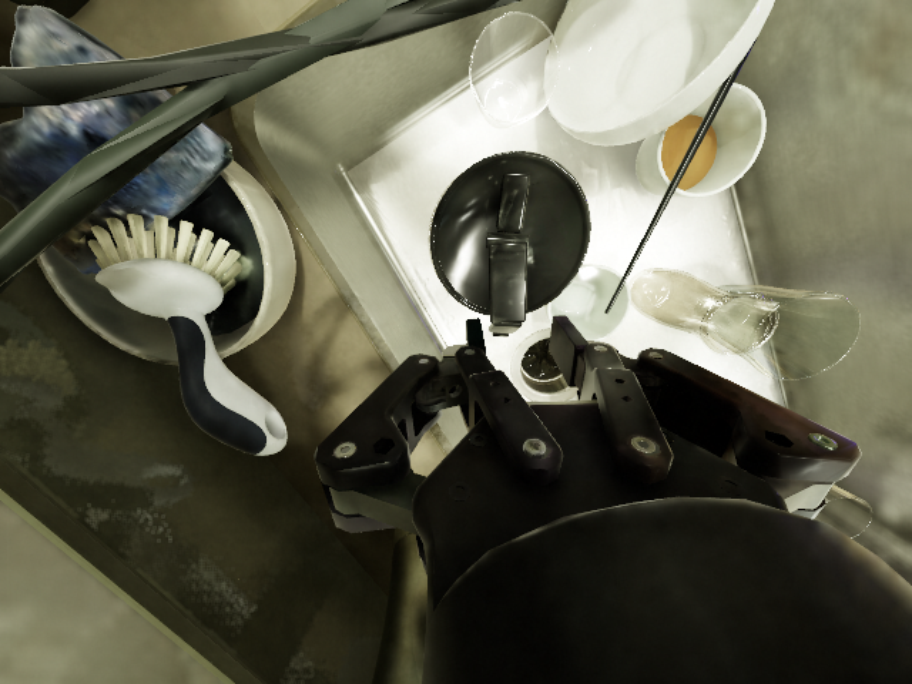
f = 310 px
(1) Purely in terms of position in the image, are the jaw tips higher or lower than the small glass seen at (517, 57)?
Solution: lower
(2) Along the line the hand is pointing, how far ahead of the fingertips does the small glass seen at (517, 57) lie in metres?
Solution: 0.223
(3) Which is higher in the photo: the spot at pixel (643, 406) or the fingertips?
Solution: the fingertips
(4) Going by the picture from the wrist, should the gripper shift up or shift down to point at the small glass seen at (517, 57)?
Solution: up
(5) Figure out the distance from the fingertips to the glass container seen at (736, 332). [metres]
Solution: 0.234
